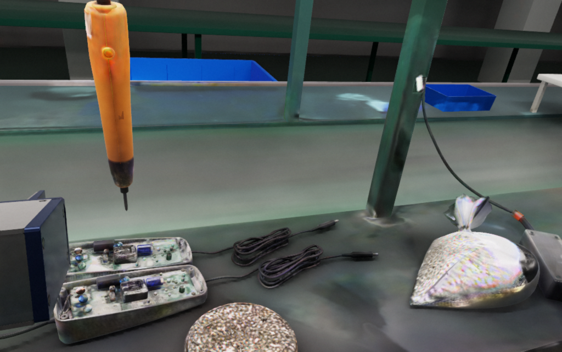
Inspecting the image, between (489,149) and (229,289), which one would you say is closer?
(229,289)

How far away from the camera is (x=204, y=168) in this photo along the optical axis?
964 mm

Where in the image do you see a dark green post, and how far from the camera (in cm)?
(393, 130), 73.0 cm

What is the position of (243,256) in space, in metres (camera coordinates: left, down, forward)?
(0.062, 0.134, 0.671)

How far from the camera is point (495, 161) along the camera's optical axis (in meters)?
1.178

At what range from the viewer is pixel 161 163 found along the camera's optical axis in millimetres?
967

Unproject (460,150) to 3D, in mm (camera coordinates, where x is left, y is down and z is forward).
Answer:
(-545, -78, 1227)

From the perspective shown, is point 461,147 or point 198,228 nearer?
point 198,228

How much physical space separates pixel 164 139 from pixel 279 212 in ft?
1.440

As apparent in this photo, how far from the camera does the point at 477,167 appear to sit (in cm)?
112.7

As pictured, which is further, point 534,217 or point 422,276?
point 534,217

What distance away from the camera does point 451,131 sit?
1374 millimetres

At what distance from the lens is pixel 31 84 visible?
1313mm

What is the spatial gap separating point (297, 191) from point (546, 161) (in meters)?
0.822

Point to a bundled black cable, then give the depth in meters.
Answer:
(270,268), 0.640 meters

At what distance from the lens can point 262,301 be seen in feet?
1.929

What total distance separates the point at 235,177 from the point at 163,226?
0.240 m

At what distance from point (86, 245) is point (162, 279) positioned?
14.2 centimetres

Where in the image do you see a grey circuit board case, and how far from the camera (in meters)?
[134, 304], 0.524 meters

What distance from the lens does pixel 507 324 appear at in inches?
23.39
